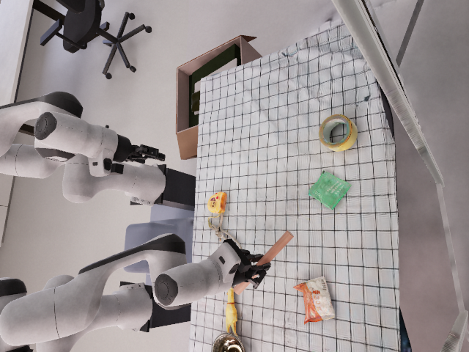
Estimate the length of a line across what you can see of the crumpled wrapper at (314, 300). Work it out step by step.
Actual size ≈ 7.5 cm
Endpoints: (304, 304), (329, 296)
Apparent size = √((329 − 304)² + (304 − 296)²) = 26 px
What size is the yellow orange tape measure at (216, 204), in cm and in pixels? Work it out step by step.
Actual size ≈ 7.5 cm
Endpoints: (215, 213), (218, 192)
Apparent size = √((218 − 215)² + (213 − 192)²) = 21 px
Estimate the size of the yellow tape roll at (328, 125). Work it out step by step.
Actual size ≈ 10.9 cm
Endpoints: (323, 121), (353, 144)
Apparent size = √((353 − 323)² + (144 − 121)²) = 38 px
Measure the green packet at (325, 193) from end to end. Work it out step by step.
Actual size ≈ 8.8 cm
Endpoints: (320, 202), (337, 177)
Apparent size = √((337 − 320)² + (202 − 177)²) = 30 px
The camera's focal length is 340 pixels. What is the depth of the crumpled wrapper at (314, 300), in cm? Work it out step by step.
Distance from the camera = focal length × actual size / apparent size = 340 × 7.5 / 26 = 98.1 cm
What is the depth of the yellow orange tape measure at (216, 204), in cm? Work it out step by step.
Distance from the camera = focal length × actual size / apparent size = 340 × 7.5 / 21 = 121.4 cm
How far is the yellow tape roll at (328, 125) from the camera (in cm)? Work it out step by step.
Distance from the camera = focal length × actual size / apparent size = 340 × 10.9 / 38 = 97.5 cm
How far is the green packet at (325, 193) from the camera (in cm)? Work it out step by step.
Distance from the camera = focal length × actual size / apparent size = 340 × 8.8 / 30 = 99.7 cm
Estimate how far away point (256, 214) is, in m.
1.131
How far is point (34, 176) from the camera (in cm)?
114.7
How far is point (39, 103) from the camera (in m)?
0.886
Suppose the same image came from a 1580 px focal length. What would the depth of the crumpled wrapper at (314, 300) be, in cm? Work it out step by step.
Distance from the camera = focal length × actual size / apparent size = 1580 × 7.5 / 26 = 455.8 cm
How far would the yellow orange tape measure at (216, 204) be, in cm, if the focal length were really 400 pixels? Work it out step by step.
Distance from the camera = focal length × actual size / apparent size = 400 × 7.5 / 21 = 142.9 cm
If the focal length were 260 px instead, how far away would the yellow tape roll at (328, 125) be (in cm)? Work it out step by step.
Distance from the camera = focal length × actual size / apparent size = 260 × 10.9 / 38 = 74.6 cm
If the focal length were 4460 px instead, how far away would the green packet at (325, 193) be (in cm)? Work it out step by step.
Distance from the camera = focal length × actual size / apparent size = 4460 × 8.8 / 30 = 1308.3 cm
